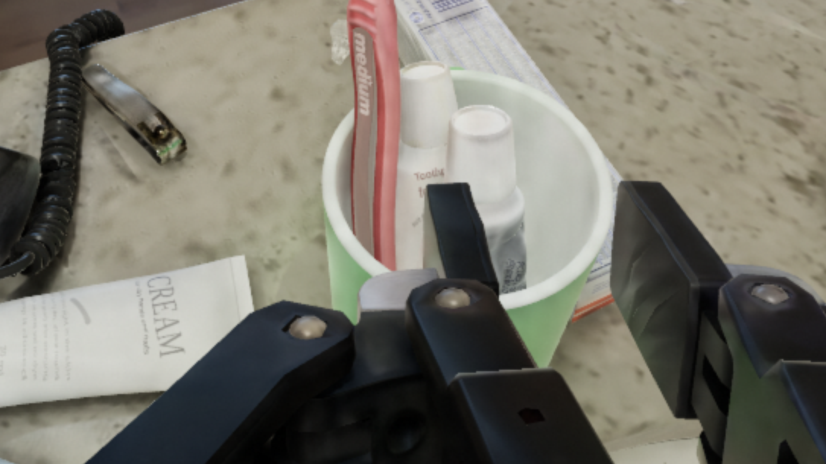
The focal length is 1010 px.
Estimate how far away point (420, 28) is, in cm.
37.7
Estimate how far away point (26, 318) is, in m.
0.30
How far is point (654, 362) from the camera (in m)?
0.15
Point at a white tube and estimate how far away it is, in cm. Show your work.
Pixel: (63, 346)
Edges: (74, 289), (94, 395)
Size in pixels = sqrt((94 - 74)**2 + (395 - 289)**2) = 108 px
Actual size ~ 3.4 cm
Depth = focal length * actual size / size in pixels = 1010 * 3.4 / 108 = 31.8 cm
